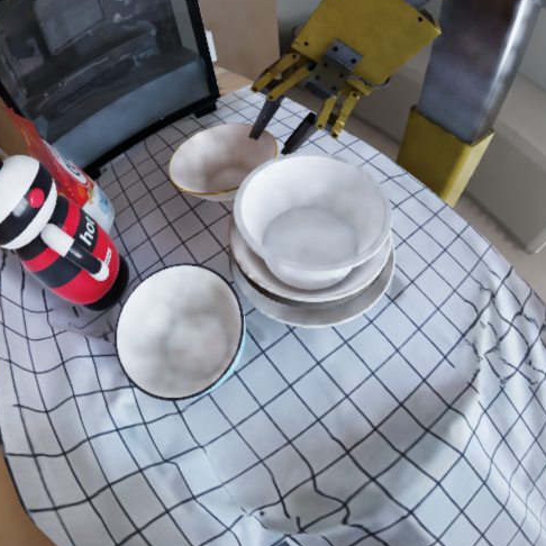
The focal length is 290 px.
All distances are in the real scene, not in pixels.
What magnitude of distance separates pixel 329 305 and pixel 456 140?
0.46m

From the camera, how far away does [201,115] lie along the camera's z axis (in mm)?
539

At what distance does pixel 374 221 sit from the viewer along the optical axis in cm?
27.0

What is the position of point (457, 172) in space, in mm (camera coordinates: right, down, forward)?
(381, -217, 498)

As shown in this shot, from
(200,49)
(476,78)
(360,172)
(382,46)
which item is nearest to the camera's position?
(382,46)

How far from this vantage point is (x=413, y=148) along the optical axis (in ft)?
1.83

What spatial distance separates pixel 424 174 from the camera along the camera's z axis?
57.8 centimetres

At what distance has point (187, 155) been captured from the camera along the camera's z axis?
1.327ft

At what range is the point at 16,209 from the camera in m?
0.18

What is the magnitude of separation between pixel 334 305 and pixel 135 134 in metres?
0.49

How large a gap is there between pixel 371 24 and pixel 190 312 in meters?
0.34

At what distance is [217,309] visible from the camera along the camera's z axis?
323mm

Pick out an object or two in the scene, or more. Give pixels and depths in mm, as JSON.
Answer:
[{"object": "blue bowl", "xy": [205, 339], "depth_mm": 316}, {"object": "white tub", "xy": [280, 206], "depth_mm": 330}]

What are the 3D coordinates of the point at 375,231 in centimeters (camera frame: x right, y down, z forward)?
(9.6, -3.9, 25.9)

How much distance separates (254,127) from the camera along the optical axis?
31.4 cm

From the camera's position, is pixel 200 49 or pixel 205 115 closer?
pixel 200 49

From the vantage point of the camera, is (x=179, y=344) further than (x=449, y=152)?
No

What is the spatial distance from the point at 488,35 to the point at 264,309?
541 millimetres
